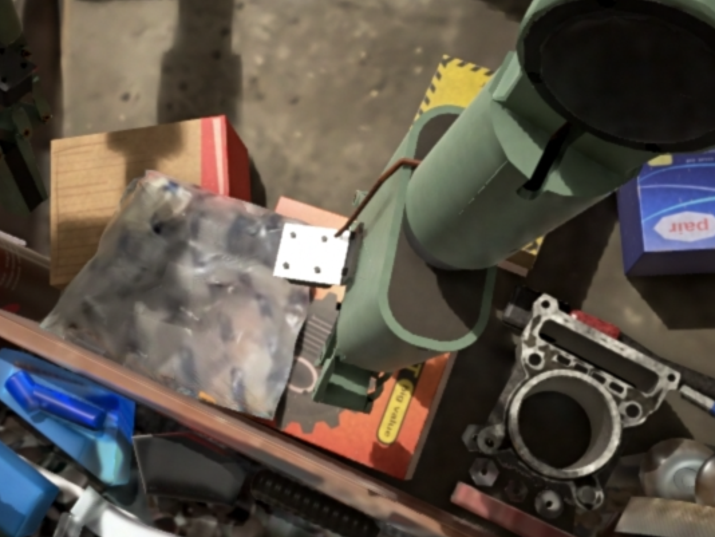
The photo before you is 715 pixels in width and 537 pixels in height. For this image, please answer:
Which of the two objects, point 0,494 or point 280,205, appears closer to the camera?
point 0,494

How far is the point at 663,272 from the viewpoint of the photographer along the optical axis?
64.8 cm

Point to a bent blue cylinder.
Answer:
(76,410)

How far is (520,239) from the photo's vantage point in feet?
0.84

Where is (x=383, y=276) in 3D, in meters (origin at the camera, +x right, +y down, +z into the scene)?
(0.010, 0.003, 0.310)

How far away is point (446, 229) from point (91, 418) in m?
0.37

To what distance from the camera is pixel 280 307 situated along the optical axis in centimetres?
58.4

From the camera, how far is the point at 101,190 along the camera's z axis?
0.65 metres

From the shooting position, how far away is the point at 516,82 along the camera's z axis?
0.21m

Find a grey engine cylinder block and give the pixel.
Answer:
(613, 426)

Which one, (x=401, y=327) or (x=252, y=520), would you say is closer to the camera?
(x=401, y=327)

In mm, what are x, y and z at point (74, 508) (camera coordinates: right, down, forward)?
(-197, 167, 557)

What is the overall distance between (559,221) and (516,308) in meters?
0.42

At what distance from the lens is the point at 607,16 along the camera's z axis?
17.3 cm

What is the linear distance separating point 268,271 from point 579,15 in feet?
1.42

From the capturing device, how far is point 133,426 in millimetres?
588

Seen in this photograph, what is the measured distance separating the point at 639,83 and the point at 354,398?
287mm

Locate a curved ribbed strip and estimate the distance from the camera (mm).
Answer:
(640,518), 564 mm

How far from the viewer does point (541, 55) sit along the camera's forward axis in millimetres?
193
